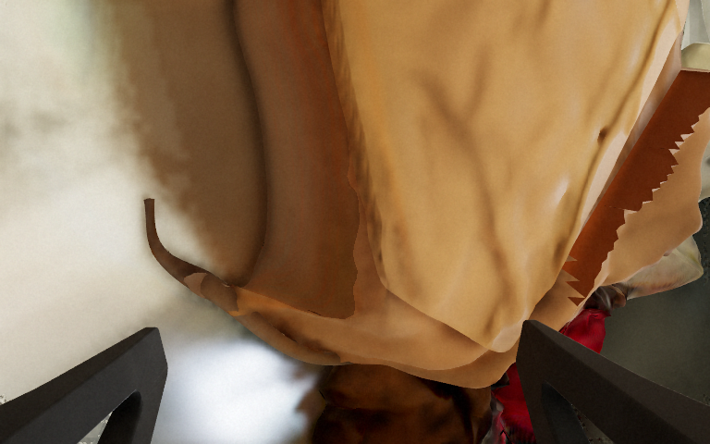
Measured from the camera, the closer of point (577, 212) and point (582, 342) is point (577, 212).
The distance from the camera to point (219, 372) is 249 millimeters.
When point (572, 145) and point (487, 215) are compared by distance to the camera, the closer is point (487, 215).
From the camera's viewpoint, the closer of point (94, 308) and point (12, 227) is point (12, 227).
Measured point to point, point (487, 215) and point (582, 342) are 323 millimeters apart.
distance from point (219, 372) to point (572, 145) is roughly 201 millimeters
